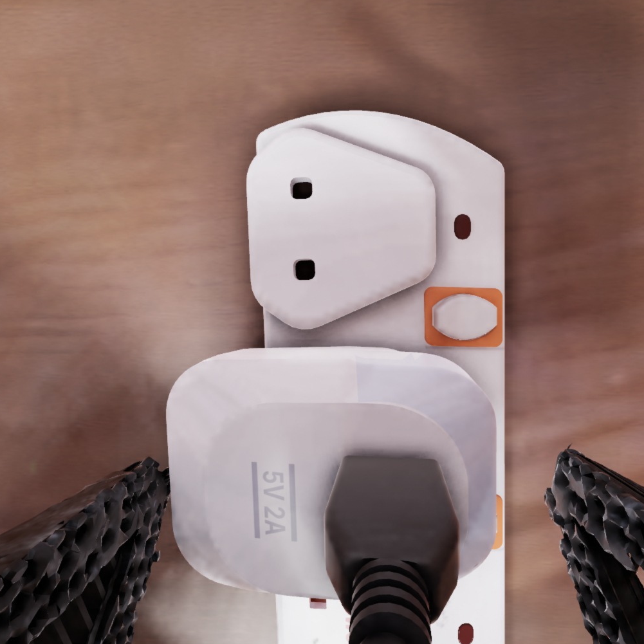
Between the white plug @ <332, 200> and the usb plug @ <388, 519>, the one closer to the camera is the usb plug.
Along the camera's viewing axis, pixel <272, 102> is 12.7 cm out.
Along the optical axis, pixel <166, 172> is offset behind pixel <381, 404> by 5.9 cm.
Between pixel <574, 486> and pixel <515, 593>, the one more in the foreground is pixel <574, 486>.
A straight line from the white plug @ <332, 200> to pixel <574, 486> would be 7.9 cm long.
Seen from the camera, pixel <363, 177> lies at a depth of 9.6 cm.
